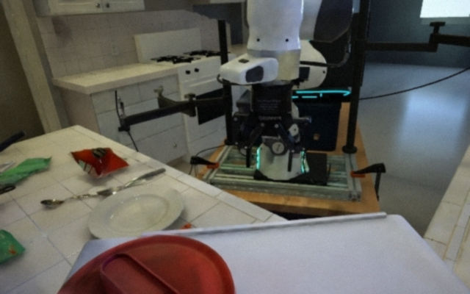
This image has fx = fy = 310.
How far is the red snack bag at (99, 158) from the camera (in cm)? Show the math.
True size ≈ 8.7 cm
Edges: (98, 147), (102, 177)
Apparent size = √((102 - 98)² + (177 - 147)²) = 30 px
Depth = focal length · true size / apparent size = 310 · 8.7 / 30 = 89.9 cm
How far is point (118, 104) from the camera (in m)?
2.28
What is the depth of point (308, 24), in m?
0.52
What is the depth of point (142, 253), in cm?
23.9
